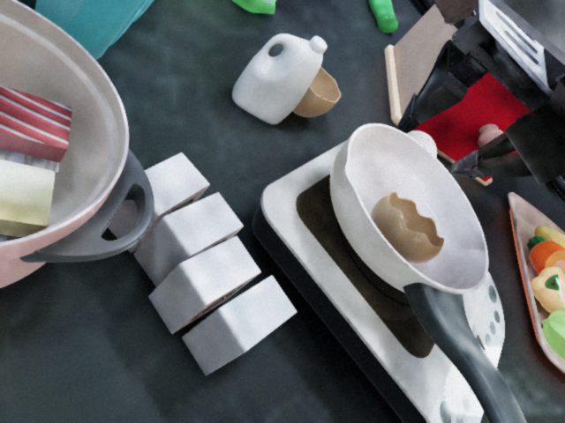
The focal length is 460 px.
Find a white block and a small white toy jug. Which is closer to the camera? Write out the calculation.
White block: pixel (217, 270), depth ≈ 19.5 cm
Small white toy jug: pixel (259, 86), depth ≈ 31.2 cm
Comparison: 19.5 < 31.2
Closer: white block
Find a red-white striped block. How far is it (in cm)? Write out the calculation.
Pixel: (21, 112)
Edge pixels: (24, 154), (38, 96)
Span in pixels = √((38 - 24)² + (154 - 96)²) = 60 px
True span ≈ 2.6 cm
Distance = focal length × true span / span in pixels = 460 × 2.6 / 60 = 19.9 cm
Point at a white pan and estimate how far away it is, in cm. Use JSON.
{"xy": [380, 152], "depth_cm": 31.0}
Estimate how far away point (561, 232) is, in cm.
54.7
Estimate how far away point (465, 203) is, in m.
0.31
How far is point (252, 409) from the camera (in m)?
0.21
